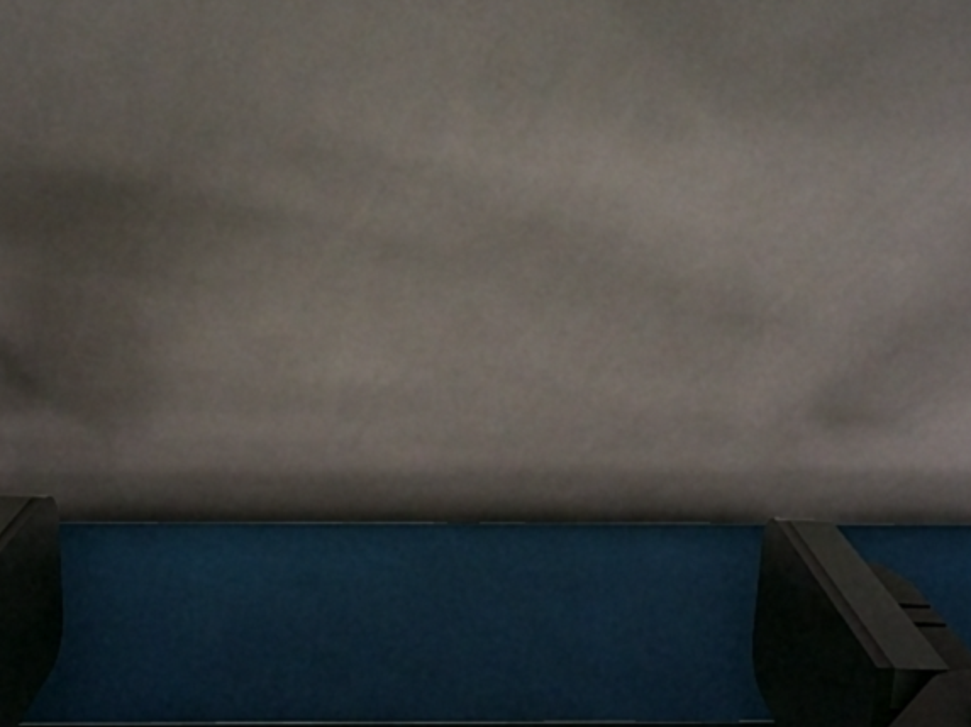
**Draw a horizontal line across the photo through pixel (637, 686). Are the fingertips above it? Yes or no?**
yes

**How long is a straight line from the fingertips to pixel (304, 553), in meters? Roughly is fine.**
0.02

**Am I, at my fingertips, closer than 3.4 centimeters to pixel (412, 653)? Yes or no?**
yes

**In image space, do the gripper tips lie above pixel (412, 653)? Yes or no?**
yes

